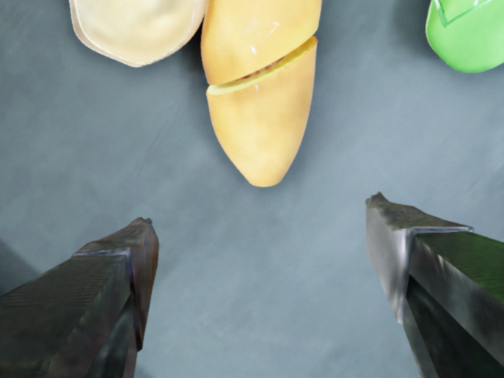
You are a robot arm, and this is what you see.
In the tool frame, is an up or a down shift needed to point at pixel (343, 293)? down
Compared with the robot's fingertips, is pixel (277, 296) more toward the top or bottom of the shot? bottom
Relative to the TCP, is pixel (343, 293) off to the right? yep
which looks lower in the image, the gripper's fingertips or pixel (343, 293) pixel (343, 293)
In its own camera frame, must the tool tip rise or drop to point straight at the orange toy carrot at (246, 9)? up
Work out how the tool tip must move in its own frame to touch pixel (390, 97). right: 2.0 inches, up: 0.1 inches, forward: 2.5 inches
